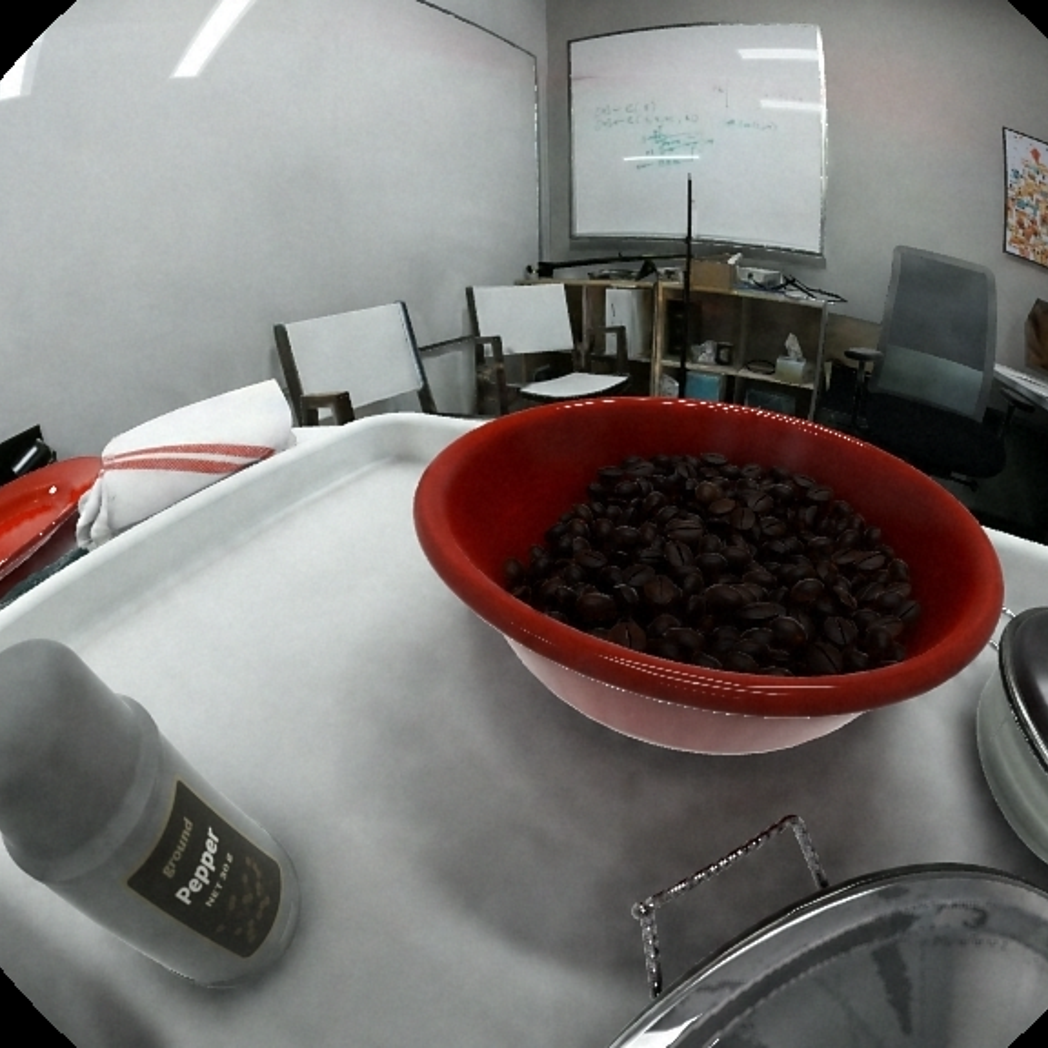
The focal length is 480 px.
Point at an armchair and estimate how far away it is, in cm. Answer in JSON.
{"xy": [575, 386], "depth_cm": 175.3}
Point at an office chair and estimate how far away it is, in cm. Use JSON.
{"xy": [901, 408], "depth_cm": 120.8}
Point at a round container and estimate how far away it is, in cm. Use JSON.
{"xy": [1012, 761], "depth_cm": 7.0}
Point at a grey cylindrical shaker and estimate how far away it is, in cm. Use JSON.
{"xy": [57, 723], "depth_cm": 3.5}
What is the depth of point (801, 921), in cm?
4.2
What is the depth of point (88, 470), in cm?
27.3
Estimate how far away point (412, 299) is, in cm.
161.2
